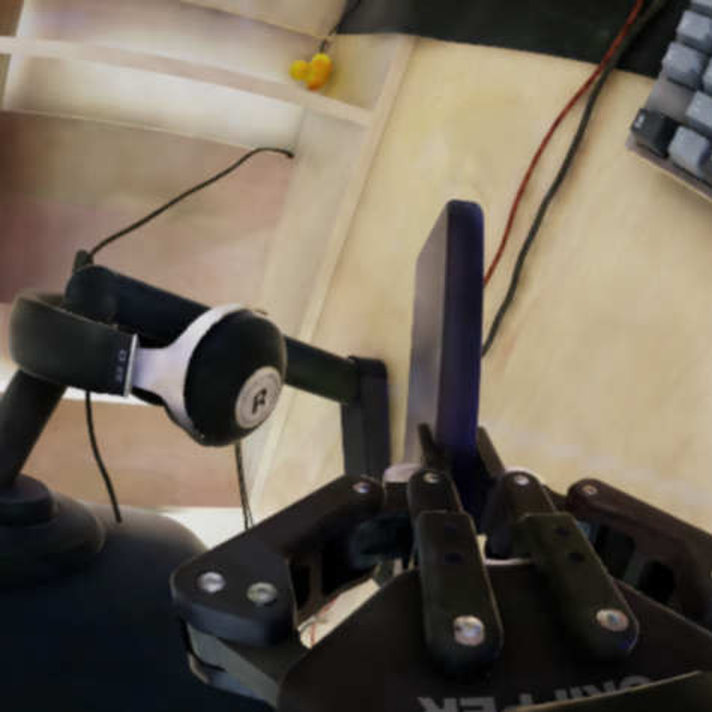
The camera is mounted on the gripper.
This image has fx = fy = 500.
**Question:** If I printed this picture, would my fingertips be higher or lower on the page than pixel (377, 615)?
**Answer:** The fingertips are higher in the picture.

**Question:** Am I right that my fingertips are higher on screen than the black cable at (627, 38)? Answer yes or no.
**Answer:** No.

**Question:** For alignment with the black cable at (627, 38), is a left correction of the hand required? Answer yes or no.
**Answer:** No

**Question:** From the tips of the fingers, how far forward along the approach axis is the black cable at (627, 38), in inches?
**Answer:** Close to 4.2 in.

